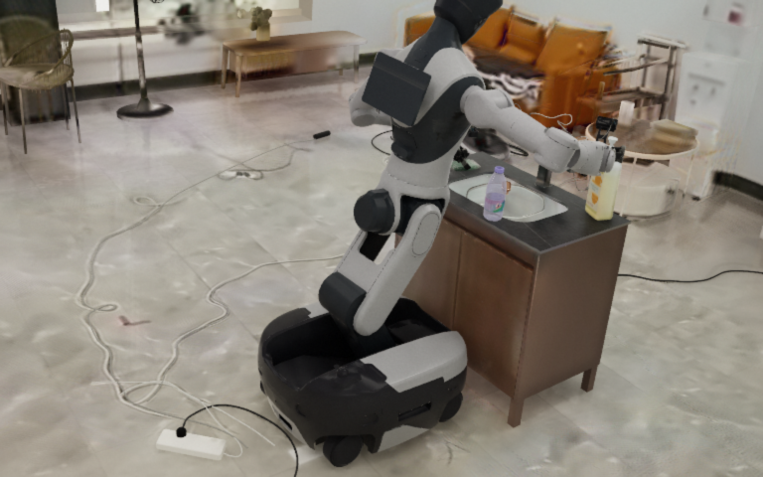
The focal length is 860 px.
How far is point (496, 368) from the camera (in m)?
3.246
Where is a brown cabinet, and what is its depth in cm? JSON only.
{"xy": [493, 333], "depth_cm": 321.3}
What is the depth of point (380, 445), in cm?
300.4
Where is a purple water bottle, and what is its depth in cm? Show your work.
Position in the image: (498, 180)
Endpoints: (492, 220), (498, 172)
Apparent size = √((498 − 492)² + (220 − 172)²) = 48 px
Actual size ≈ 17.5 cm
Distance from the camera = focal length × actual size ÷ apparent size = 860 × 17.5 ÷ 48 = 313.5 cm
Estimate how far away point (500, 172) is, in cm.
303.5
